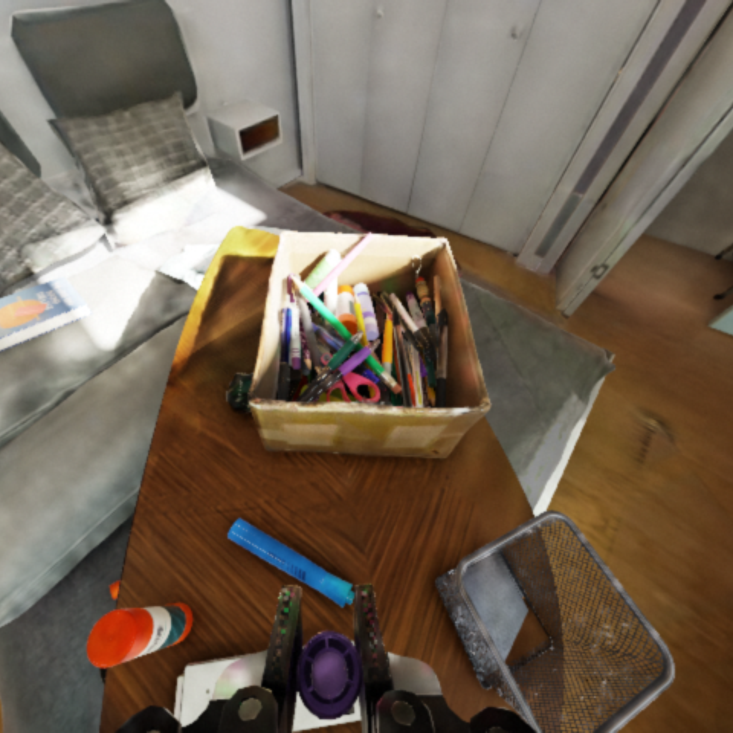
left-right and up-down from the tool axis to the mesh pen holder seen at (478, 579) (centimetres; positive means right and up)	[13.3, -10.6]
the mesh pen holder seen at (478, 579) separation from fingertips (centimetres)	24.5
